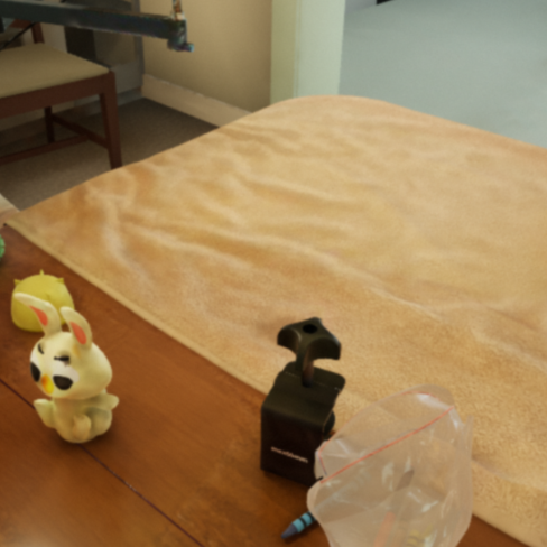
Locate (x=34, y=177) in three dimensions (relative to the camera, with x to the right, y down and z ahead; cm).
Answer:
(-86.7, -34.7, 250.4)

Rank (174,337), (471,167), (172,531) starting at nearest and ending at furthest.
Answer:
(172,531) → (174,337) → (471,167)

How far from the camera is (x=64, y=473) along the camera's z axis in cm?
51.9

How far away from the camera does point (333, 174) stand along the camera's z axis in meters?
0.925

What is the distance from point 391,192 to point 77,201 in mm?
391

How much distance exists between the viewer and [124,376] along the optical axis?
60.8 centimetres

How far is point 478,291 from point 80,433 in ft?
1.373

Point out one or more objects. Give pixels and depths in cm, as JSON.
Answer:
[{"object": "black clamp", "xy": [293, 456], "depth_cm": 50.1}, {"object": "translucent plastic bag", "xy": [382, 518], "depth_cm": 46.2}, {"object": "cream rabbit toy", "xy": [70, 376], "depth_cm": 48.9}]

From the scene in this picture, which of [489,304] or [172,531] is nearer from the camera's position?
[172,531]

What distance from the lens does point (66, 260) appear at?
74.8 cm

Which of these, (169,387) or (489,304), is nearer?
(169,387)

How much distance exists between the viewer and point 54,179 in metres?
2.493

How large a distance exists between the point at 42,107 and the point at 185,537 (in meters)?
1.924

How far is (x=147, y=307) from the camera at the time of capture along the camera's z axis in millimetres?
679

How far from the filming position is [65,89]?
217.4cm

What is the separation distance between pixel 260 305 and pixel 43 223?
0.293 metres

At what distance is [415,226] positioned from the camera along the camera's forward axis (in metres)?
0.814

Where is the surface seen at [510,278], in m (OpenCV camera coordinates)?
(0.250, 0.005, 0.739)
